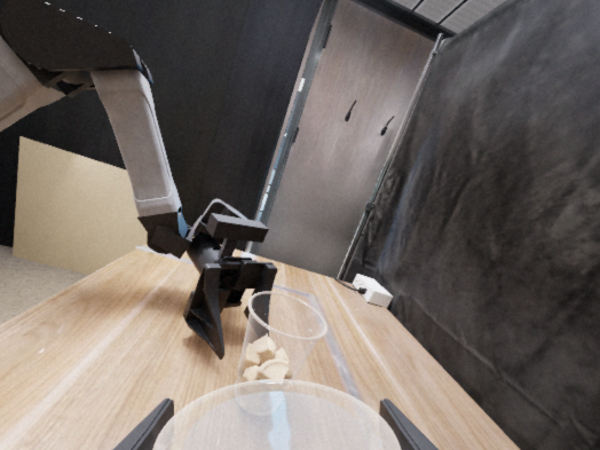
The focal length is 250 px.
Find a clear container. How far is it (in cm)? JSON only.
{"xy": [298, 325], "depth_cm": 32.3}
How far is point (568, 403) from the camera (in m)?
0.342
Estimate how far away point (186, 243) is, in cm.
39.0
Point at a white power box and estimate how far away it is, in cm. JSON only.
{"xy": [380, 295], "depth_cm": 76.7}
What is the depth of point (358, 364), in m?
0.451
